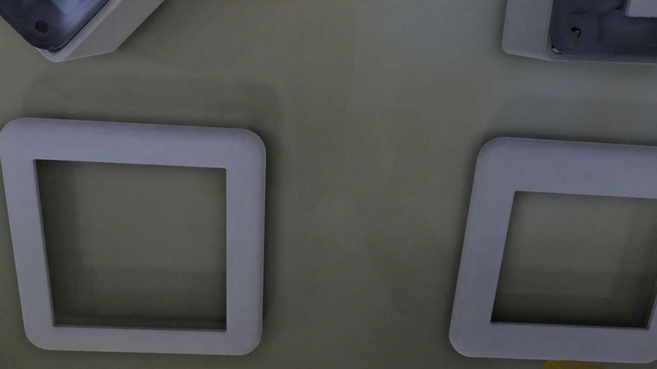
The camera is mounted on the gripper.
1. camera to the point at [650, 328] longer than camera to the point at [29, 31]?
Yes
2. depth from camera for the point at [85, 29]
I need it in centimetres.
11.8 centimetres
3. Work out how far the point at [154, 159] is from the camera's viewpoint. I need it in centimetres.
15.4 centimetres
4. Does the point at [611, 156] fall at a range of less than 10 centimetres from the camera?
No
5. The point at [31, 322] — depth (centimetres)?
17.0 centimetres
